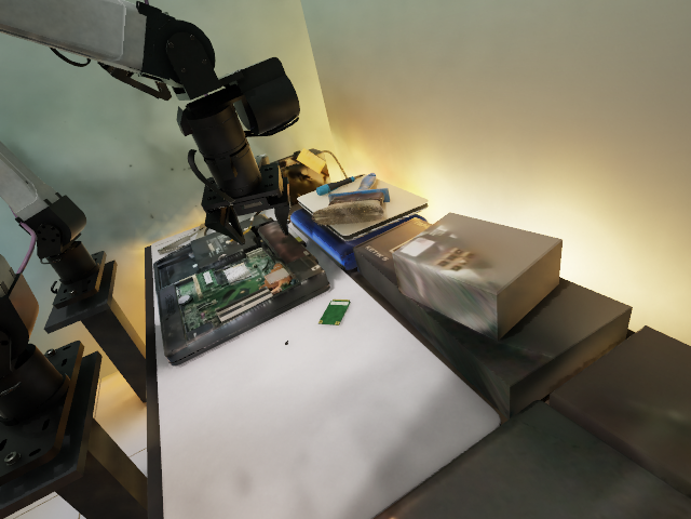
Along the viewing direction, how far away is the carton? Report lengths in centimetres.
roughly 33.2 centimetres
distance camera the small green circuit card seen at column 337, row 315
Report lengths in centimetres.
roughly 48.4 centimetres
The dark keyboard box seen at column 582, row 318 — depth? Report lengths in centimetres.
roughly 34.0 centimetres
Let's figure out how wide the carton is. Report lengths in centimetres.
roughly 15.9 centimetres
